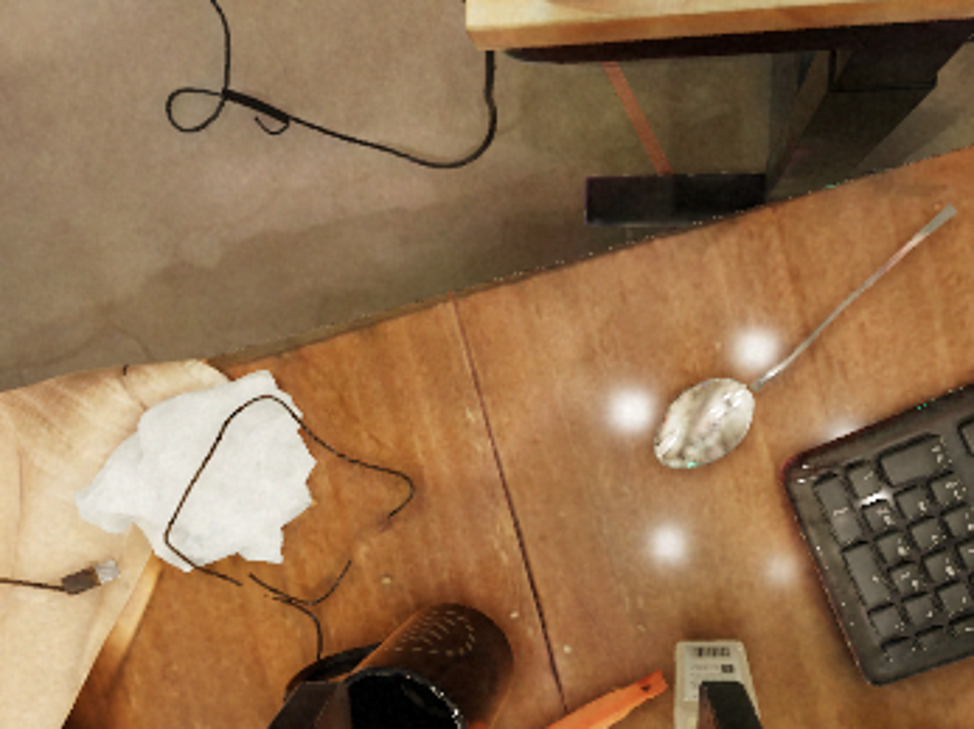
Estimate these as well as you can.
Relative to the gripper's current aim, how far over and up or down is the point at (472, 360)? Move the gripper 6.0 centimeters to the left and 2.8 centimeters up.
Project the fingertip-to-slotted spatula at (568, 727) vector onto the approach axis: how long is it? Looks like 27.4 centimeters.
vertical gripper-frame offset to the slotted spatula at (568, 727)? Offset is 19.7 centimeters down.
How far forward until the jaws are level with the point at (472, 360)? Estimated 31.9 centimeters.
